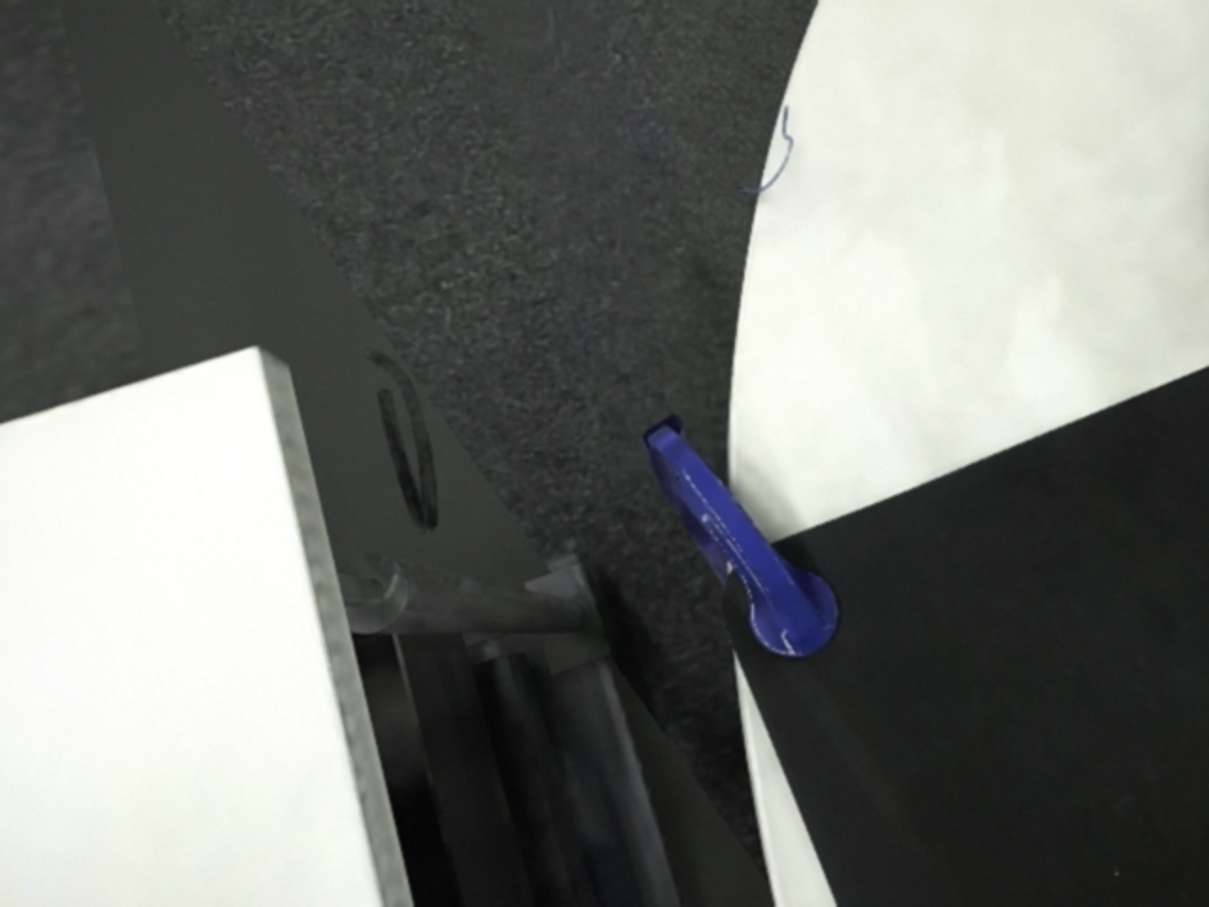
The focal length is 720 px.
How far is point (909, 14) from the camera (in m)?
0.303
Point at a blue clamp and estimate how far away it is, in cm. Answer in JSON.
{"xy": [807, 611], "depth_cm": 22.9}
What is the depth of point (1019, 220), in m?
0.282
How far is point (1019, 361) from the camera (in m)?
0.268
